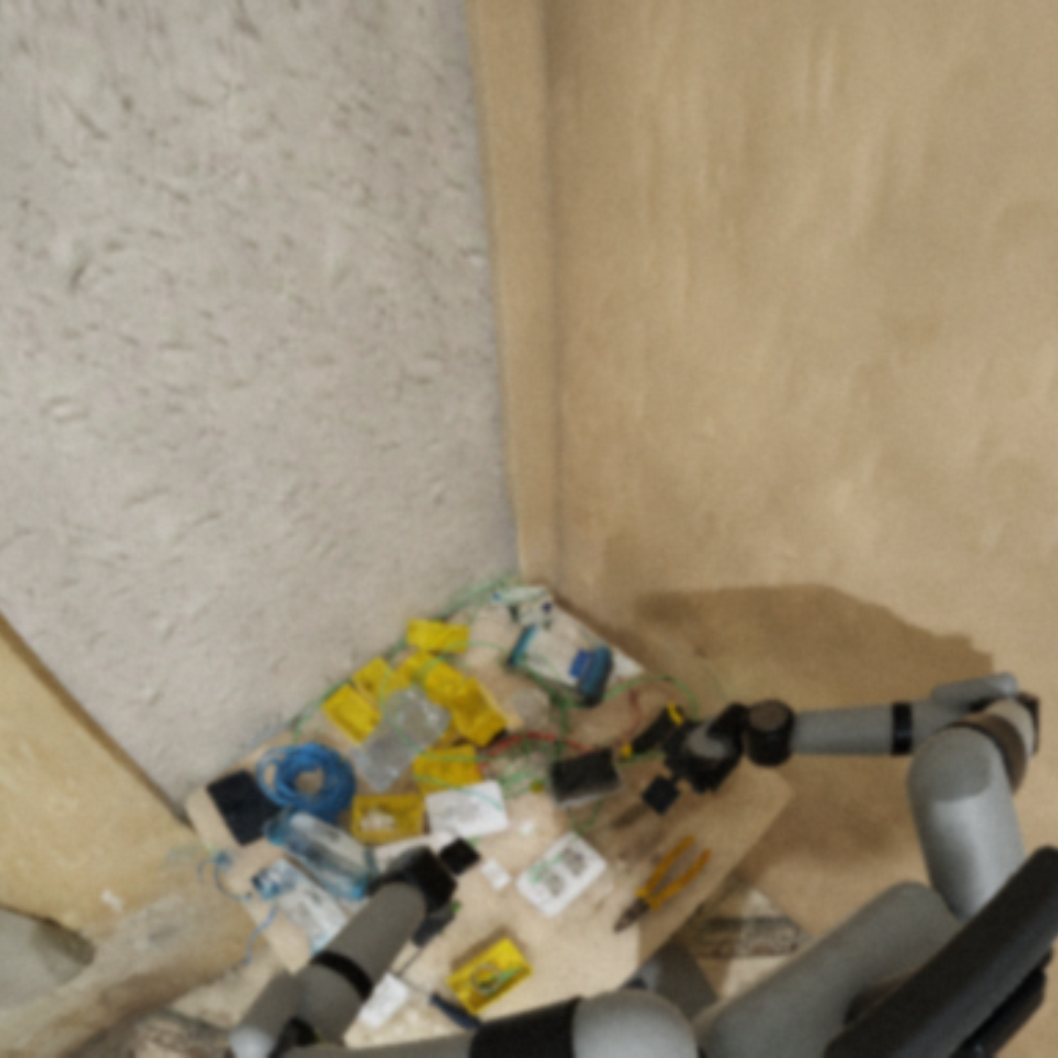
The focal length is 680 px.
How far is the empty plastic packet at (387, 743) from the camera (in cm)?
113.6
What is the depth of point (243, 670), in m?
1.028
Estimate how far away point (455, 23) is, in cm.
67.6
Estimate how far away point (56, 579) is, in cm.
73.1
